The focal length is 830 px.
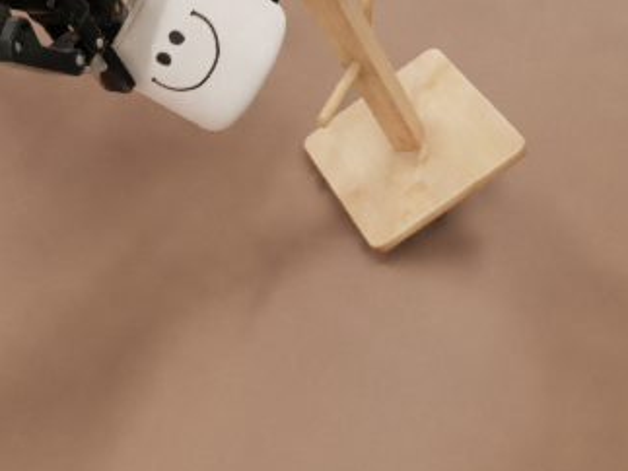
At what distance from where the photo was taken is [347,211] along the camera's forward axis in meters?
0.759

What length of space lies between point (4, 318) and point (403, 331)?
1.039ft

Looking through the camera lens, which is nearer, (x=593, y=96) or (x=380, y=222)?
(x=380, y=222)

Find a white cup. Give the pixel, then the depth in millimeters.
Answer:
[179, 59], 470 millimeters

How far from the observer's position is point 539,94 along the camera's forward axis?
3.189 feet

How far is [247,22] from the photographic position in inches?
18.85

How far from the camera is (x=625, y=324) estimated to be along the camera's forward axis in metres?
0.724

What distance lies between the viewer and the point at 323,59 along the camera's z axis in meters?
0.961

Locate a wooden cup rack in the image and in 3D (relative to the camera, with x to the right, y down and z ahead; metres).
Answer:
(418, 170), at (0.093, -0.058, 0.747)

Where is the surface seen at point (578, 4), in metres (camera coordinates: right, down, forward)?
(0.355, -0.311, 1.152)

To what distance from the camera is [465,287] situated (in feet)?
2.383

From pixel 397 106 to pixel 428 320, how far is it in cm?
18.1

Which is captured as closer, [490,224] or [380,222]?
[380,222]

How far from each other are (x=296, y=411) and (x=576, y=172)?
433 millimetres

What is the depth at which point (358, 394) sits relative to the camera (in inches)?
24.63

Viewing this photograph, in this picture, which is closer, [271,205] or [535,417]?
[535,417]

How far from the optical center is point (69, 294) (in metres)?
0.649

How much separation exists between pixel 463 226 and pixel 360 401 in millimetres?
234

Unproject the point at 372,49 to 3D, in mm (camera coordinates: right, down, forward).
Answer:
(45, -146, 659)
